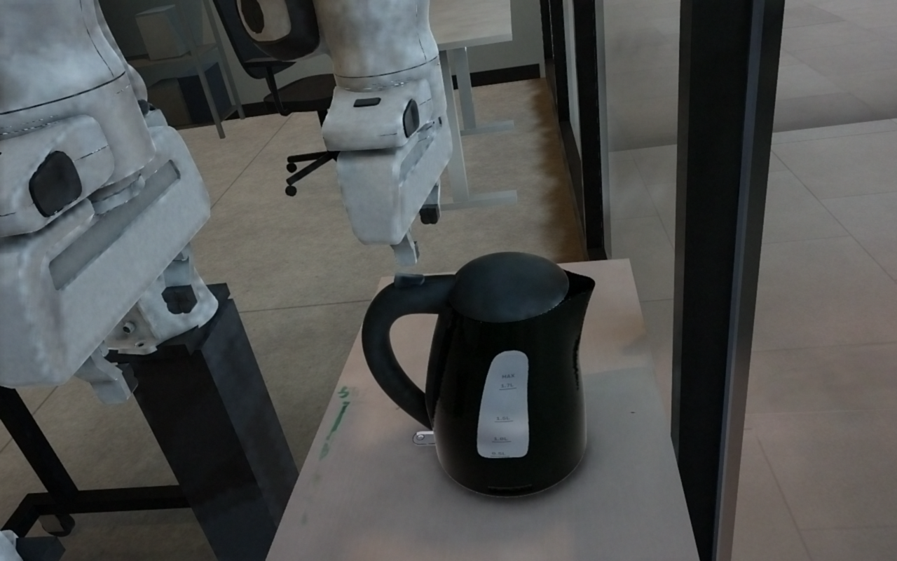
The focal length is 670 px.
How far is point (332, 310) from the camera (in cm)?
245.4
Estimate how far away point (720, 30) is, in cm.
62.7
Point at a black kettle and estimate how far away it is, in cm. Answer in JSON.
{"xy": [528, 352], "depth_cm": 58.6}
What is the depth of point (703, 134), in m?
0.680
